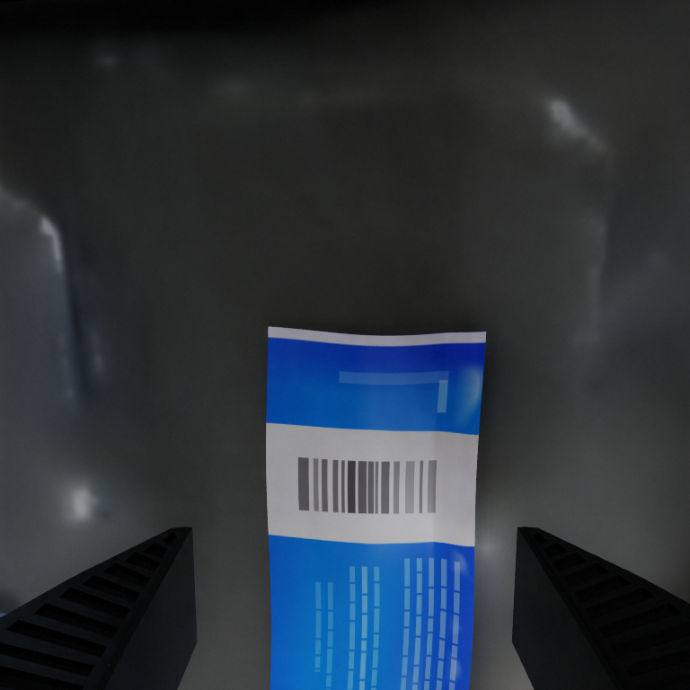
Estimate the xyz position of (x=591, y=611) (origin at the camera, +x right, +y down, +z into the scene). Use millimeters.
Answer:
(41, 45, 102)

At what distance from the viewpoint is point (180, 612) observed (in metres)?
0.121

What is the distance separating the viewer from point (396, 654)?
17.1cm

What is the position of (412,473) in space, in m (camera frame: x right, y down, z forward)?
(0.018, 0.035, 0.163)

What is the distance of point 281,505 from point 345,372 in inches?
1.62

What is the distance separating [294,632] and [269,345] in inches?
3.23

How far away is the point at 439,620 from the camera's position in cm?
17.0

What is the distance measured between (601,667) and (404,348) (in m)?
0.086

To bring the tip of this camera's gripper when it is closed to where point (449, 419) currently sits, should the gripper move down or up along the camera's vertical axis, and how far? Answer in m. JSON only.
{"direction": "up", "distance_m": 0.032}

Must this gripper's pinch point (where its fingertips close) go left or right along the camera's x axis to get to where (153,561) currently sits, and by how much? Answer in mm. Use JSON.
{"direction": "left", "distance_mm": 39}

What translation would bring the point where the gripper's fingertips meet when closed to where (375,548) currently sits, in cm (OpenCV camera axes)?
(0.6, 0.5, 2.6)

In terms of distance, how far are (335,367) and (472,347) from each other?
0.036m

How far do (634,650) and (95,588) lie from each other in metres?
0.091

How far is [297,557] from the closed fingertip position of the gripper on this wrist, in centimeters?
3.3

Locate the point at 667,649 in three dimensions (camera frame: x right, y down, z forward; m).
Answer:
(0.049, 0.046, 0.092)

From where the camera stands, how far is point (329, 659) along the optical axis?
17.2 cm

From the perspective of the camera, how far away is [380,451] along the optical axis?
16.2 centimetres

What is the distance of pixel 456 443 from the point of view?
0.527ft

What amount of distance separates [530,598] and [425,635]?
60 mm

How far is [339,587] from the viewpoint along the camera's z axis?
16.8 cm

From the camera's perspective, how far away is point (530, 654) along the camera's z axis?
0.122 m

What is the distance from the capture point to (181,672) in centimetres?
12.2

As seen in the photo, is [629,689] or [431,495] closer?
[629,689]

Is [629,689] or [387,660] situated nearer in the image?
[629,689]

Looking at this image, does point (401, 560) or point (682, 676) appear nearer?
point (682, 676)
